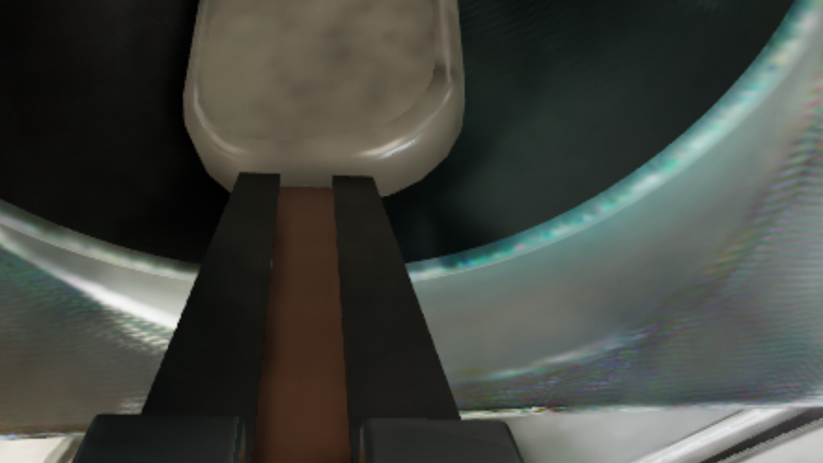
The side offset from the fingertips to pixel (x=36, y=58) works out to 2.6 cm left.
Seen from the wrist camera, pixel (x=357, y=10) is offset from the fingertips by 0.6 cm right.
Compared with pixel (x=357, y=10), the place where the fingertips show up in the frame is lower.
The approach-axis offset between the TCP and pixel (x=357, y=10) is 1.5 cm.
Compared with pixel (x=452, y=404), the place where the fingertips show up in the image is higher.
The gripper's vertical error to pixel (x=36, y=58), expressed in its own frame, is 1.7 cm up.
